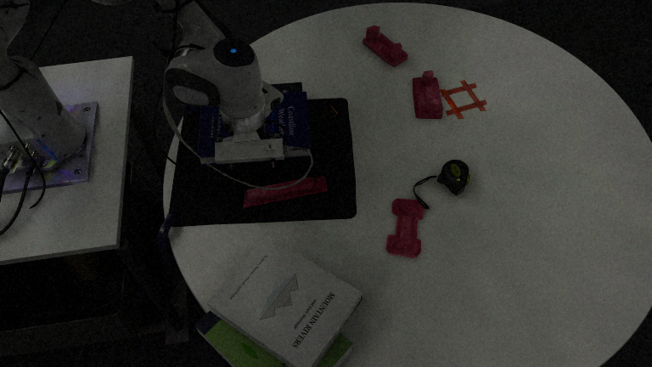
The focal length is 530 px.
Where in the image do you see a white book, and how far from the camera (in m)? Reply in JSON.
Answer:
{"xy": [282, 296], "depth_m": 1.019}

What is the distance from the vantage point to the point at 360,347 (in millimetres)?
1042

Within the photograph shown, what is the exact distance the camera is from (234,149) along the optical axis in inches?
40.62

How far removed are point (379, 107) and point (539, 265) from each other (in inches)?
21.81

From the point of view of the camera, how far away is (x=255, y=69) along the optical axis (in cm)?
94.8

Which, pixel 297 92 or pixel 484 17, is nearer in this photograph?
pixel 297 92

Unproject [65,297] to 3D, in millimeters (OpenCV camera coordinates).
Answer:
(-710, 312, 1458)

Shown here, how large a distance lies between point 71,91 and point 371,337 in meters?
1.016

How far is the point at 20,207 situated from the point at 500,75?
1.232m

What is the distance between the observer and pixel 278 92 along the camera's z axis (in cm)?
108.7

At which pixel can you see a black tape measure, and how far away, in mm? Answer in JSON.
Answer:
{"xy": [459, 177], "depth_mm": 1221}

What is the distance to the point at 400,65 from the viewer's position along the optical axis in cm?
148.5

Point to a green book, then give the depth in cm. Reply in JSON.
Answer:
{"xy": [236, 354], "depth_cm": 99.6}

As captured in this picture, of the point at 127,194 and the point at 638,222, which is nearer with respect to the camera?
the point at 638,222

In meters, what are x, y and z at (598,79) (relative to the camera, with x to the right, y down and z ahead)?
(0.735, -0.280, 1.437)

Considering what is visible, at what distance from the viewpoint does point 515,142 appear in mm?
1322

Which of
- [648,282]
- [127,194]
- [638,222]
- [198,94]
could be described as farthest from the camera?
[127,194]

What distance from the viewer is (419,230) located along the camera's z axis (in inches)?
46.70

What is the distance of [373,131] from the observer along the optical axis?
1353 millimetres

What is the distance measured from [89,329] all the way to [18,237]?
19.02 inches

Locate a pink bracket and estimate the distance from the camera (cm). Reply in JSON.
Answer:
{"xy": [424, 95], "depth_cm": 140.9}
